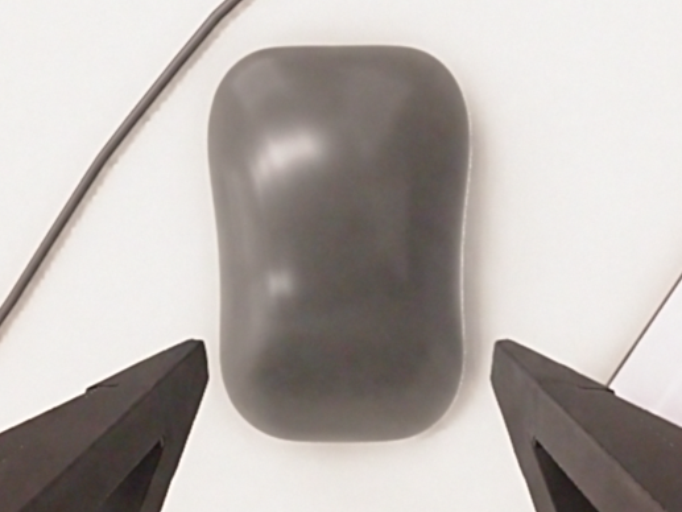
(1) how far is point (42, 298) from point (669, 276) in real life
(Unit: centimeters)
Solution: Around 17.2 cm.
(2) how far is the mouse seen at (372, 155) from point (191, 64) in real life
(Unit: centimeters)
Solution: Around 6.1 cm.
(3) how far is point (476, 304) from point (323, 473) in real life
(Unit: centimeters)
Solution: Around 6.7 cm.
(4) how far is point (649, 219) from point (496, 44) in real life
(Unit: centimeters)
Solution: Around 6.2 cm.
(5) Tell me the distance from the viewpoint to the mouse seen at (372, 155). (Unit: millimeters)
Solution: Close to 162 mm.
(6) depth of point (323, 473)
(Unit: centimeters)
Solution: Somewhere near 22.0 cm.
